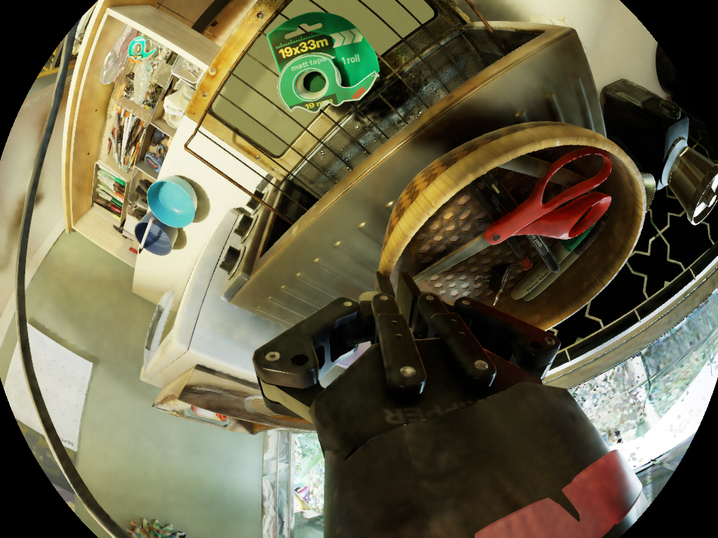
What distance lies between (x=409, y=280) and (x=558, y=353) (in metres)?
0.393

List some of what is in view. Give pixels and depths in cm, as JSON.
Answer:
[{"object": "wooden tray", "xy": [221, 394], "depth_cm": 30.5}, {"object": "wire rack", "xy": [201, 160], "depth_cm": 24.0}, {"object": "red handled scissors", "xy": [559, 222], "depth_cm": 14.9}]

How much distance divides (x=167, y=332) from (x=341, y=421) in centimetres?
40.8

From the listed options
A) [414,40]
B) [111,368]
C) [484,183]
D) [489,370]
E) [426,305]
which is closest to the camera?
[489,370]

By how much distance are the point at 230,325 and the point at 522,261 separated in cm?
38.3

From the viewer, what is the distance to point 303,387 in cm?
7.9

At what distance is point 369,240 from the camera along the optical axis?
0.211m

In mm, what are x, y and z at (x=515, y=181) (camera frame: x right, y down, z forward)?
(114, -64, 157)

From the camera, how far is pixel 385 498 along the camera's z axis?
0.030 meters

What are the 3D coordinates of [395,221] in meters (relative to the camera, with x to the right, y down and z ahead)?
(0.021, -0.028, 0.151)

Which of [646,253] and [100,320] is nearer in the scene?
[646,253]

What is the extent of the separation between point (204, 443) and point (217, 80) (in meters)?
0.999

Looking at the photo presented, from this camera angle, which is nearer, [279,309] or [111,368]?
[279,309]

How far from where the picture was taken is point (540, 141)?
87 millimetres

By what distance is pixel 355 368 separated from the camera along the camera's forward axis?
0.270 ft

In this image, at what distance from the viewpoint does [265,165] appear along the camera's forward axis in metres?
0.339

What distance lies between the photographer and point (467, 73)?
0.241 meters

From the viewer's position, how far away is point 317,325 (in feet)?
0.334
